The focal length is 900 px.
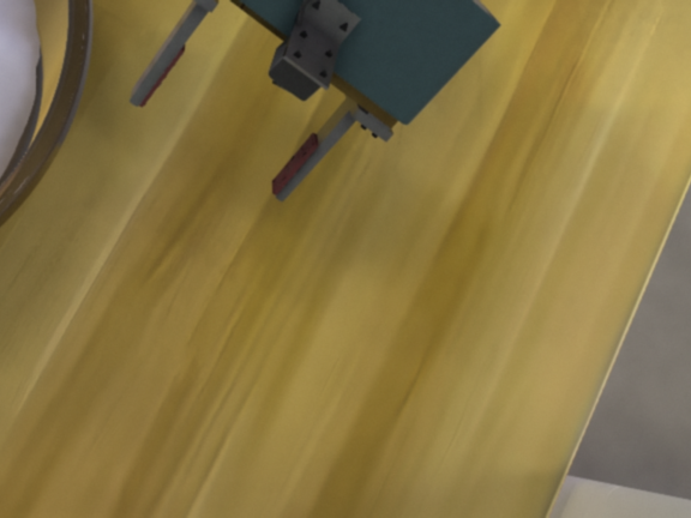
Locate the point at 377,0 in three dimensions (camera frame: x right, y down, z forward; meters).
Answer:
(0.016, -0.130, 0.453)

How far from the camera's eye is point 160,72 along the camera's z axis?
0.473 metres

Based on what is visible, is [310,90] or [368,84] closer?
[310,90]

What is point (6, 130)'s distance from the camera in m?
0.564

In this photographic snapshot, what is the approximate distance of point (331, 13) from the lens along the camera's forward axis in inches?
17.77

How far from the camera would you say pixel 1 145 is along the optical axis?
56.6 centimetres

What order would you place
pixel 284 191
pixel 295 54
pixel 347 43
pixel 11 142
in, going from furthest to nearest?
pixel 11 142 > pixel 284 191 > pixel 347 43 > pixel 295 54

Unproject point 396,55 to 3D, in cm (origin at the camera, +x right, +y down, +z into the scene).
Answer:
(2.7, -10.6, 47.0)

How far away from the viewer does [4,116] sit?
1.827 feet

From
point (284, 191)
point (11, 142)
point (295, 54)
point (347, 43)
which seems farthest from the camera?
point (11, 142)

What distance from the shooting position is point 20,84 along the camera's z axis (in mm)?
556

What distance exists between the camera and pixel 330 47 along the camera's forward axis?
45.4cm

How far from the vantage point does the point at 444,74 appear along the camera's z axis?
0.479 m

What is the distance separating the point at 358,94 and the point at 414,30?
0.150 feet

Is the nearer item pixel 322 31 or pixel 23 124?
pixel 322 31

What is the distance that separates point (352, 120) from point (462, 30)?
78 mm

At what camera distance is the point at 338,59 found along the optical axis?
1.535 ft

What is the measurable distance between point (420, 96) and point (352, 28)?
0.180ft

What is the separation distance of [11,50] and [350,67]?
218mm

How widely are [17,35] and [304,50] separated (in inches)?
8.67

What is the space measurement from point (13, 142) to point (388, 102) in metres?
0.252

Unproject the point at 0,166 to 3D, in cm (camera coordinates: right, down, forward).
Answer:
(-21.9, -5.9, 57.3)

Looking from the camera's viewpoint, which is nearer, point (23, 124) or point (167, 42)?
point (167, 42)
